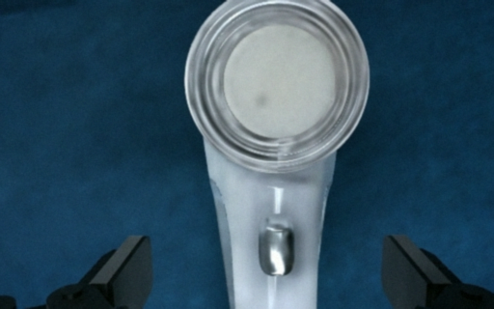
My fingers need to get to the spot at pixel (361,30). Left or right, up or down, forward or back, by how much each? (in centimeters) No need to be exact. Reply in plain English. For the tool tip to get to the spot at pixel (361,30), move it 5 cm to the right, 9 cm up and 7 cm forward.
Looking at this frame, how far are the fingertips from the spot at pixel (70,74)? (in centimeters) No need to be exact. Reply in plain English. From the fingertips, the distance to the spot at pixel (70,74) comes to 14 cm.
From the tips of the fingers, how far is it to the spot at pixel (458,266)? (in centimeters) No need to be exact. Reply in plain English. From the end effector fingertips to the spot at pixel (458,266) it is 14 cm.
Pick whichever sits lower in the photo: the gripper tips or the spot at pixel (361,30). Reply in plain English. In the photo, the gripper tips appear lower than the spot at pixel (361,30).
